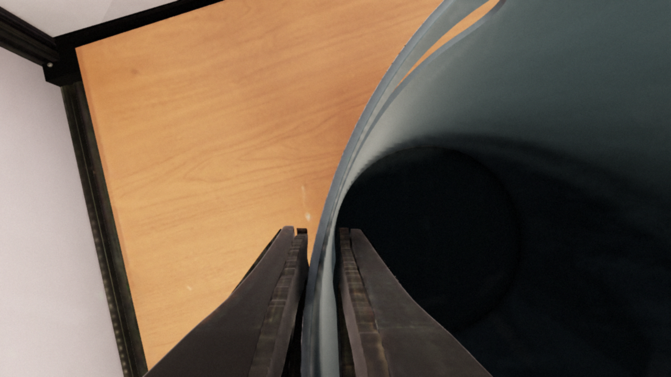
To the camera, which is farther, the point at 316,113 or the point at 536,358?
the point at 316,113

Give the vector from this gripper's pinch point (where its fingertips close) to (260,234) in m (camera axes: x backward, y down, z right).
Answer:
(-0.327, 0.037, -0.084)

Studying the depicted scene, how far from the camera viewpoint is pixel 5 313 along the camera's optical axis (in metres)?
0.345

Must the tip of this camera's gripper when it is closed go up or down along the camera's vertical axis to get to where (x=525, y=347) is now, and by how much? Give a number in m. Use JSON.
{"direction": "down", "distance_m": 0.109}

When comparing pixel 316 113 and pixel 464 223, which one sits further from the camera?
pixel 316 113

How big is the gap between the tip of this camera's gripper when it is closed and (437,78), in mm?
104

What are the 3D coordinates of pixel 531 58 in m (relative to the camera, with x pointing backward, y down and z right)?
(-0.177, -0.063, 0.096)

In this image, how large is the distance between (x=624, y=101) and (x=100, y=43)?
0.538 m

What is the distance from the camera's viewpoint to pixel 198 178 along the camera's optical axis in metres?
0.435

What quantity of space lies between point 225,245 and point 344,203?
163mm

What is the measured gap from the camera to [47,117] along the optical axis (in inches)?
18.40

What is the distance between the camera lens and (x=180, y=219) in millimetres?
432

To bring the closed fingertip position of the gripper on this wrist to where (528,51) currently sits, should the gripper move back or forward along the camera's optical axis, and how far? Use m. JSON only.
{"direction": "forward", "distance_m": 0.069}

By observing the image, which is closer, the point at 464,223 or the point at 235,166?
the point at 464,223

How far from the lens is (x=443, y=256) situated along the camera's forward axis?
359 millimetres

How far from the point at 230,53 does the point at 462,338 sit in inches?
16.09

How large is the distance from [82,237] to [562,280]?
54.1cm

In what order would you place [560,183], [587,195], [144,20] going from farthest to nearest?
[144,20], [560,183], [587,195]

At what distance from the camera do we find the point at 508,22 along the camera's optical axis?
0.434 ft

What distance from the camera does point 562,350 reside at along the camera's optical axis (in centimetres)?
26.2

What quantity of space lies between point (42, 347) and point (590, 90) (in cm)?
52.1

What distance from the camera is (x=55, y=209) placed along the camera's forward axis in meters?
0.439

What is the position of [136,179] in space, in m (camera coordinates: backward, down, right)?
(-0.439, -0.011, -0.241)

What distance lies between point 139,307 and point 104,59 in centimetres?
30.8

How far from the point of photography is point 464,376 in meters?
0.045

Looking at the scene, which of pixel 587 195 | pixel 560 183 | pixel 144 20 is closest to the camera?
pixel 587 195

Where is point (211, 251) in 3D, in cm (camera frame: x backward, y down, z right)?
(-42.7, 7.5, -14.6)
